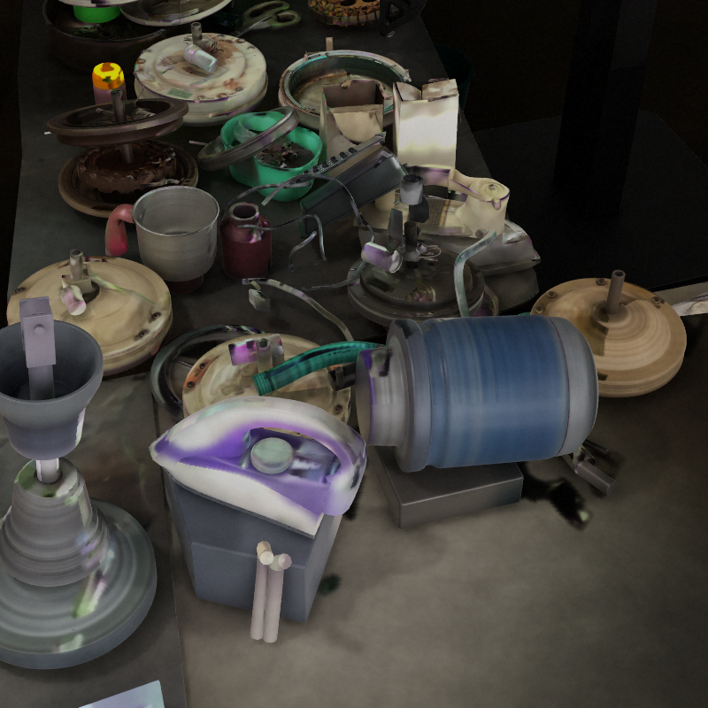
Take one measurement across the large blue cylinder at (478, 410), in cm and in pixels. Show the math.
Actual span ≈ 24.5 cm
Edges: (360, 430), (598, 391)
Span in the image = √((598 - 360)² + (430 - 391)²) = 241 px
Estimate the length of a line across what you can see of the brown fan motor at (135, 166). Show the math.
Actual span ≈ 13.4 cm
Edges: (77, 175), (175, 161)
Span in the image = √((175 - 77)² + (175 - 161)²) = 99 px
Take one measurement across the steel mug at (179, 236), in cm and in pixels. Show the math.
Actual span ≈ 13.4 cm
Edges: (124, 204), (215, 258)
Span in the image = √((215 - 124)² + (258 - 204)²) = 106 px
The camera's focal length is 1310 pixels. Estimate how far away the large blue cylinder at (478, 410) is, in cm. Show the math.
Distance = focal length × actual span / span in the image = 1310 × 24.5 / 241 = 133.2 cm
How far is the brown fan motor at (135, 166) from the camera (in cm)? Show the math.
Distance = focal length × actual span / span in the image = 1310 × 13.4 / 99 = 177.3 cm
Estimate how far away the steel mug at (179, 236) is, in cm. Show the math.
Distance = focal length × actual span / span in the image = 1310 × 13.4 / 106 = 165.6 cm
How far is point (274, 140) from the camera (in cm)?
179.3
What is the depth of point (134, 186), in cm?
176.2
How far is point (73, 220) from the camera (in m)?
1.80
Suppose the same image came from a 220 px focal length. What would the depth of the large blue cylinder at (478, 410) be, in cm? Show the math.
Distance = focal length × actual span / span in the image = 220 × 24.5 / 241 = 22.4 cm
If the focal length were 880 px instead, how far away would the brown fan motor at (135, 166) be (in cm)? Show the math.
Distance = focal length × actual span / span in the image = 880 × 13.4 / 99 = 119.1 cm
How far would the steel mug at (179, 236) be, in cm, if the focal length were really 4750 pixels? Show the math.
Distance = focal length × actual span / span in the image = 4750 × 13.4 / 106 = 600.5 cm
